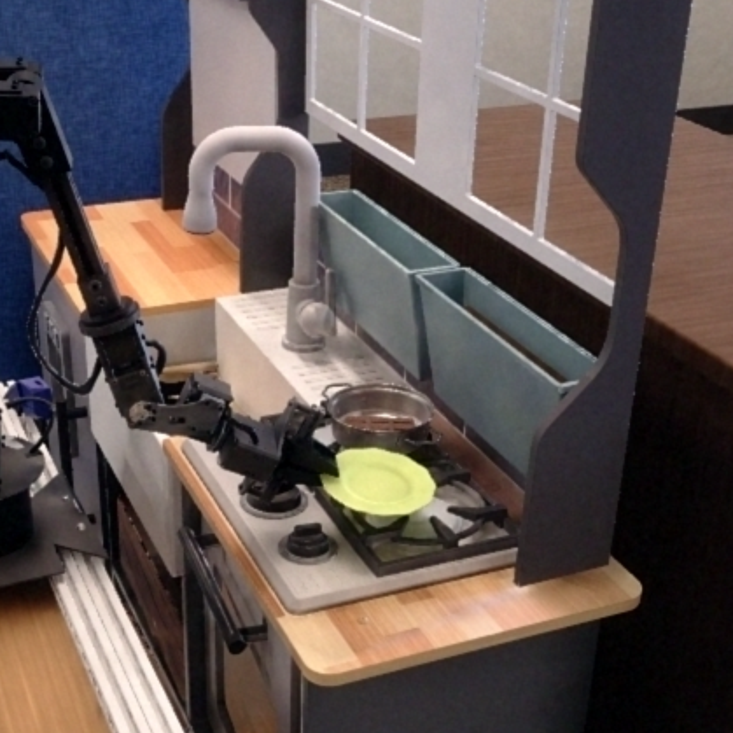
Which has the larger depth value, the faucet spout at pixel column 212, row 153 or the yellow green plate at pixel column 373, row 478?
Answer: faucet spout
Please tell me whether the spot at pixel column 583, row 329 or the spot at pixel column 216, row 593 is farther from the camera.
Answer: spot at pixel column 583, row 329
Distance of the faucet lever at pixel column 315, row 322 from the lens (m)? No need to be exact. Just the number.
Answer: 1.4
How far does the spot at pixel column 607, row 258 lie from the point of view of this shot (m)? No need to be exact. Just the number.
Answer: 1.3
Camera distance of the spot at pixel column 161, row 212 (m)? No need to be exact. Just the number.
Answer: 1.8
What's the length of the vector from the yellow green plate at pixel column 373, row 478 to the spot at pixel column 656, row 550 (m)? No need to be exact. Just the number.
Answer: 0.3
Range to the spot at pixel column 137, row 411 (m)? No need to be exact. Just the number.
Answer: 1.0
